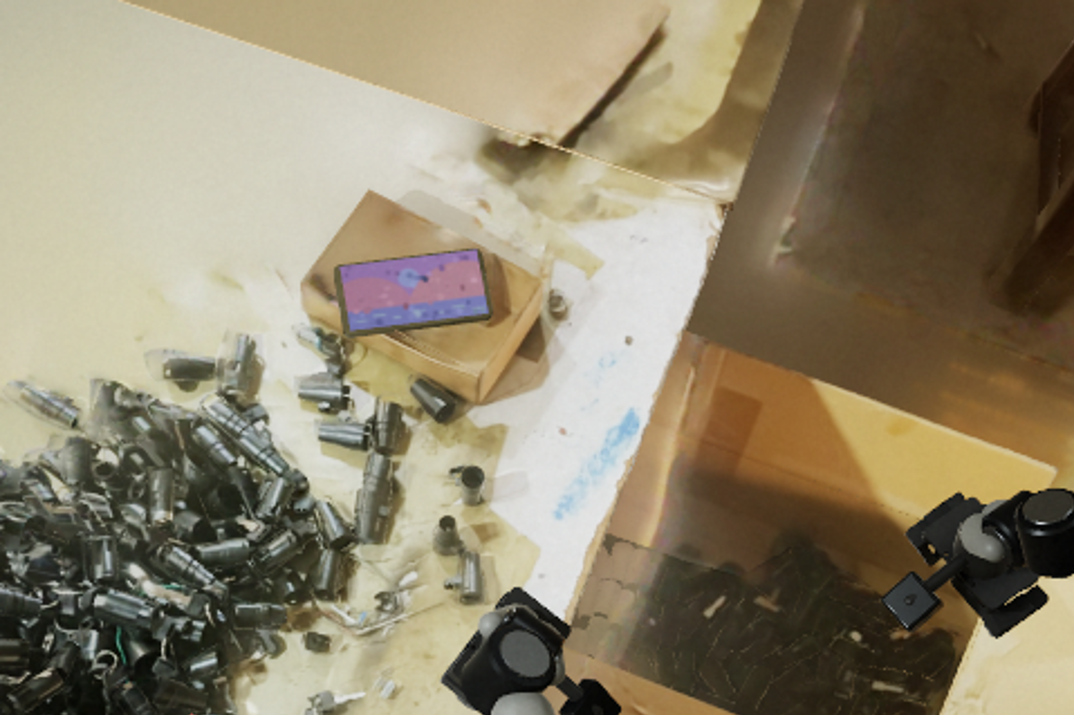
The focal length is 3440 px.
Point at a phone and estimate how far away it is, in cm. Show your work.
Position in the image: (429, 292)
Endpoints: (338, 302), (488, 283)
Span in pixels = sqrt((488 - 338)**2 + (302 - 283)**2) = 151 px
Real span ~ 14.2 cm
Distance from the camera = focal length * real span / span in pixels = 3440 * 14.2 / 151 = 323.5 cm
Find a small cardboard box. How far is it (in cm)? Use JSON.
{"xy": [474, 359], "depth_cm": 322.6}
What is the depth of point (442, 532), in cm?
315.2
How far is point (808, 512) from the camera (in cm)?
362.2
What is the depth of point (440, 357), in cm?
321.6
